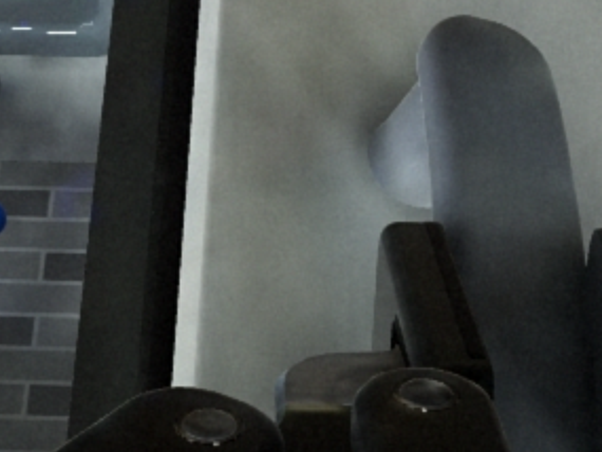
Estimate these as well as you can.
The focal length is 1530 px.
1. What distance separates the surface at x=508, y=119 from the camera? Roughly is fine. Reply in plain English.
The surface at x=508, y=119 lies at roughly 7 inches from the camera.
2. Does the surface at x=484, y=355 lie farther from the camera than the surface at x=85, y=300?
No.
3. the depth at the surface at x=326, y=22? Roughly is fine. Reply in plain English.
Seen from the camera, the surface at x=326, y=22 lies at a depth of 8 inches.
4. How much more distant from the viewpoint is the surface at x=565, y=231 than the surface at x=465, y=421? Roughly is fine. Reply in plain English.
Relative to the camera, the surface at x=565, y=231 is deeper than the surface at x=465, y=421 by 2 inches.
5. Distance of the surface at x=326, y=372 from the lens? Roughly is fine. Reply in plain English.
In this image, the depth of the surface at x=326, y=372 is roughly 6 inches.
